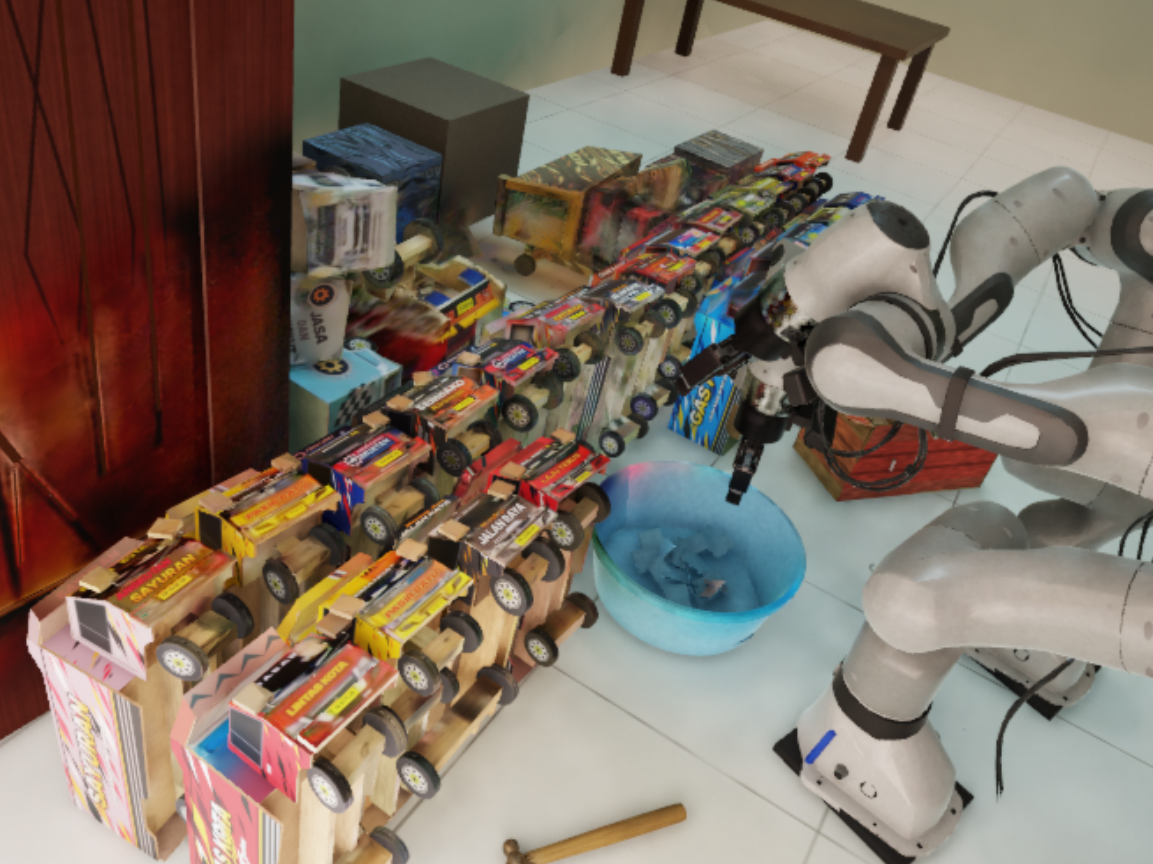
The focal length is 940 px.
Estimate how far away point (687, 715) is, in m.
1.244
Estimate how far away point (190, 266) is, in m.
0.946
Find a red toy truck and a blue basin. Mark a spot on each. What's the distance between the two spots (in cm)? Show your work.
Red toy truck: pixel (277, 775), depth ≈ 77.9 cm
Blue basin: pixel (719, 556), depth ≈ 144.2 cm
Gap across the image ≈ 45.8 cm
Depth gap = 144.2 - 77.9 = 66.3 cm
Total distance = sqrt(gap across the image^2 + depth gap^2) = sqrt(45.8^2 + 66.3^2) = 80.6 cm
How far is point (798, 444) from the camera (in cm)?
178.7
